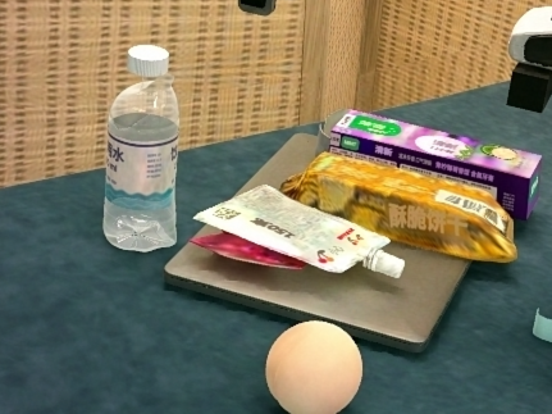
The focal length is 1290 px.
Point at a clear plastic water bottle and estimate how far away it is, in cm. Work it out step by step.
Pixel: (138, 218)
Edges: (106, 161), (176, 163)
Apparent size = sqrt((176 - 106)^2 + (163 - 161)^2) = 70 px
Physical size: about 5.3 cm
Distance = focal length * physical size / apparent size = 1290 * 5.3 / 70 = 97.7 cm
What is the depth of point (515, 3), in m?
2.26
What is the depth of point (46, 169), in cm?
183.7
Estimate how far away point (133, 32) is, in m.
1.81
